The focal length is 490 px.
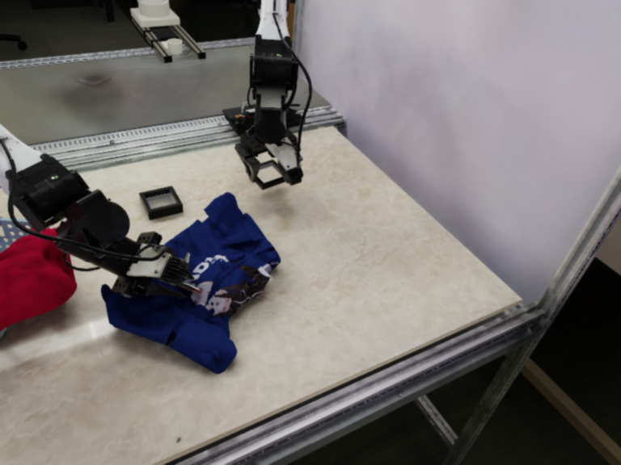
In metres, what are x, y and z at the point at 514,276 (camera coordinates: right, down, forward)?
(0.418, 0.090, 1.010)

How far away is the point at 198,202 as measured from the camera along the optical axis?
1053mm

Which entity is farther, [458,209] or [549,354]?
[549,354]

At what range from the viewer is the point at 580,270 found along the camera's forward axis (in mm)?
851

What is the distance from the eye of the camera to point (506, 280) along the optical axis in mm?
1032

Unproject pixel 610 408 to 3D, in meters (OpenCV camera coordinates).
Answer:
(1.001, 0.589, 1.643)

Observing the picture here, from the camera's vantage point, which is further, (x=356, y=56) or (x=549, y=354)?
(x=549, y=354)

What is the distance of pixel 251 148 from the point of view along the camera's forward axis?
38.16 inches

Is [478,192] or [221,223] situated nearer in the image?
[221,223]

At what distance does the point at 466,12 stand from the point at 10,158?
82.4 centimetres

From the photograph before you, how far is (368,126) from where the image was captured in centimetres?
132.4

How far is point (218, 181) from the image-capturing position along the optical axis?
44.01 inches

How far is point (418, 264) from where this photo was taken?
3.182ft

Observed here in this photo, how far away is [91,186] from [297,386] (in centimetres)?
64.2

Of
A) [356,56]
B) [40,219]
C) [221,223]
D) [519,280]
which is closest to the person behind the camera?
[40,219]

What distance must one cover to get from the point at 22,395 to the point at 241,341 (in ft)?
1.030

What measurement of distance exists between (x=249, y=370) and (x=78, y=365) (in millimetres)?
253

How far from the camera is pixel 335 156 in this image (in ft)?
4.090

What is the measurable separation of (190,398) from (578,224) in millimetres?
701

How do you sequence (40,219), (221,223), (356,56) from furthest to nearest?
1. (356,56)
2. (221,223)
3. (40,219)

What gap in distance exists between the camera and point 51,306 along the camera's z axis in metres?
0.749

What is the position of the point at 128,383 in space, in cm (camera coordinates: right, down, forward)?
(-26.4, 22.0, 71.8)

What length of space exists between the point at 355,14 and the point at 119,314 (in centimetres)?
93.5
